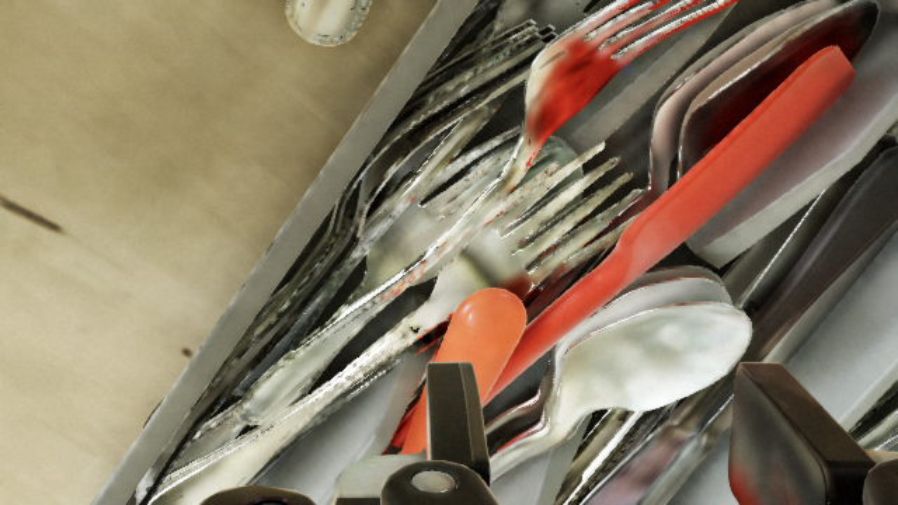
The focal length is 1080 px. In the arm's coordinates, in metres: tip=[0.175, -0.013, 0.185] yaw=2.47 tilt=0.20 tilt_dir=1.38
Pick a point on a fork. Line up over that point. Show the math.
Fork: at (486, 264)
Where the gripper would land: (448, 85)
Error right in the picture: about 0.010 m
Error up in the picture: about -0.053 m
Picture right, in the arm's axes = (cos(yaw), sin(yaw)) = (cos(2.47), sin(2.47)) = (-0.783, 0.622)
Picture up, in the arm's axes = (-sin(yaw), cos(yaw)) = (-0.622, -0.783)
Move = error right * picture right + error up * picture up = 0.010 * (-0.783, 0.622) + (-0.053) * (-0.622, -0.783) = (0.025, 0.048) m
Goal = tip + move = (0.175, -0.013) + (0.025, 0.048) = (0.200, 0.035) m
Distance to move = sqrt(0.025^2 + 0.048^2) = 0.054 m
Lined up to begin with (within 0.02 m)? 0.054 >= 0.02, so no
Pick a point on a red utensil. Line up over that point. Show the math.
Red utensil: at (657, 236)
Where the gripper would land: (448, 85)
Error right in the picture: about 0.056 m
Error up in the picture: about -0.035 m
Picture right, in the arm's axes = (cos(yaw), sin(yaw)) = (cos(2.47), sin(2.47)) = (-0.783, 0.622)
Picture up, in the arm's axes = (-sin(yaw), cos(yaw)) = (-0.622, -0.783)
Move = error right * picture right + error up * picture up = 0.056 * (-0.783, 0.622) + (-0.035) * (-0.622, -0.783) = (-0.022, 0.062) m
Goal = tip + move = (0.175, -0.013) + (-0.022, 0.062) = (0.153, 0.049) m
Distance to move = sqrt((-0.022)^2 + 0.062^2) = 0.066 m
Lined up to begin with (within 0.02 m)? 0.066 >= 0.02, so no
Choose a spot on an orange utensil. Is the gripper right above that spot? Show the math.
Orange utensil: at (493, 326)
Where the gripper would land: (448, 85)
Error right in the picture: about 0.009 m
Error up in the picture: about -0.063 m
Picture right, in the arm's axes = (cos(yaw), sin(yaw)) = (cos(2.47), sin(2.47)) = (-0.783, 0.622)
Picture up, in the arm's axes = (-sin(yaw), cos(yaw)) = (-0.622, -0.783)
Move = error right * picture right + error up * picture up = 0.009 * (-0.783, 0.622) + (-0.063) * (-0.622, -0.783) = (0.032, 0.055) m
Goal = tip + move = (0.175, -0.013) + (0.032, 0.055) = (0.207, 0.042) m
Distance to move = sqrt(0.032^2 + 0.055^2) = 0.064 m
Lined up (within 0.02 m)? 0.064 >= 0.02, so no
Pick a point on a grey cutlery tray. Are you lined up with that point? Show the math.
Grey cutlery tray: at (372, 118)
Where the gripper would land: (448, 85)
Error right in the picture: about -0.026 m
Error up in the picture: about 0.004 m
Picture right, in the arm's axes = (cos(yaw), sin(yaw)) = (cos(2.47), sin(2.47)) = (-0.783, 0.622)
Picture up, in the arm's axes = (-sin(yaw), cos(yaw)) = (-0.622, -0.783)
Move = error right * picture right + error up * picture up = -0.026 * (-0.783, 0.622) + 0.004 * (-0.622, -0.783) = (0.018, -0.019) m
Goal = tip + move = (0.175, -0.013) + (0.018, -0.019) = (0.193, -0.032) m
Distance to move = sqrt(0.018^2 + (-0.019)^2) = 0.026 m
Lined up (within 0.02 m)? 0.026 >= 0.02, so no
